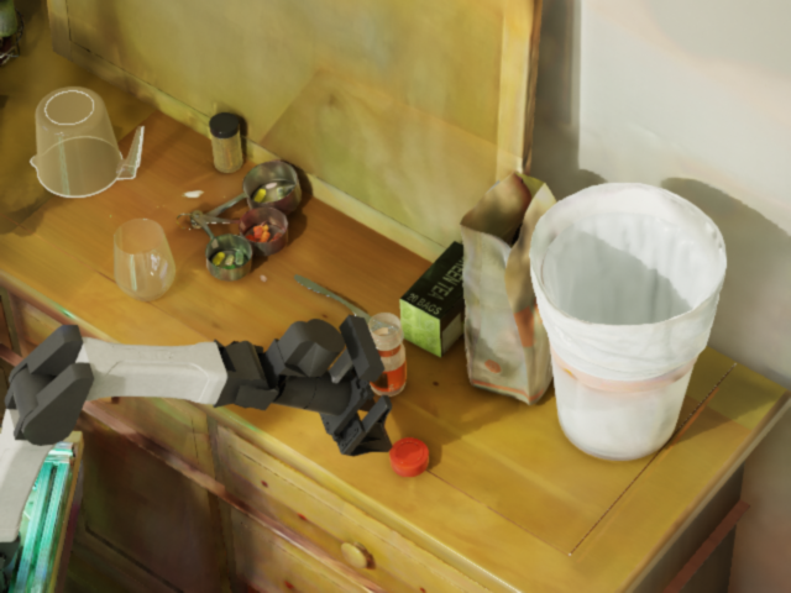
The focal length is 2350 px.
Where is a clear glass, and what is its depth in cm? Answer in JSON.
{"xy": [140, 269], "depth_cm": 328.0}
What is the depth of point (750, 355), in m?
3.250
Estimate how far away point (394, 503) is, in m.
3.104
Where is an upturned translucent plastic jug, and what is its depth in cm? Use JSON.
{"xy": [79, 159], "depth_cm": 344.8}
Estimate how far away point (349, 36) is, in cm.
321.3
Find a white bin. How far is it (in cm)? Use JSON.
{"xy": [601, 283], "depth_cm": 311.5}
